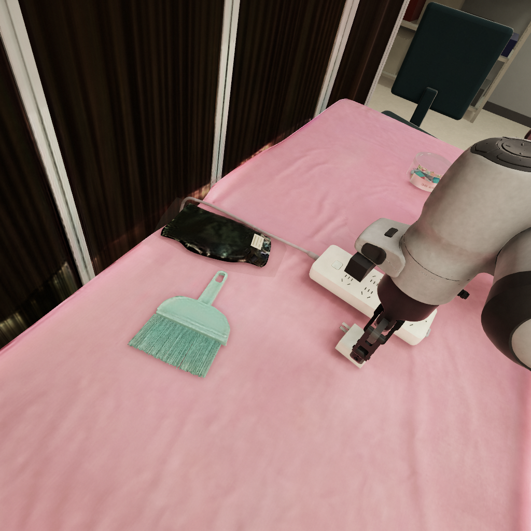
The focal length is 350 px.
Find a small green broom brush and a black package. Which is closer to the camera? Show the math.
Small green broom brush: pixel (207, 331), depth ≈ 55.1 cm
Black package: pixel (243, 256), depth ≈ 66.2 cm
Compare the depths: 55.1 < 66.2
Answer: small green broom brush
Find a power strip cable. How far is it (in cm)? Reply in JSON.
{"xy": [310, 253], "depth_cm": 69.6}
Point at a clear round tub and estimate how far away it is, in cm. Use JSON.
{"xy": [419, 179], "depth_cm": 95.1}
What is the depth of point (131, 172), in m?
1.099
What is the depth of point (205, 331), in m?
0.550
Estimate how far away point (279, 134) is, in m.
1.492
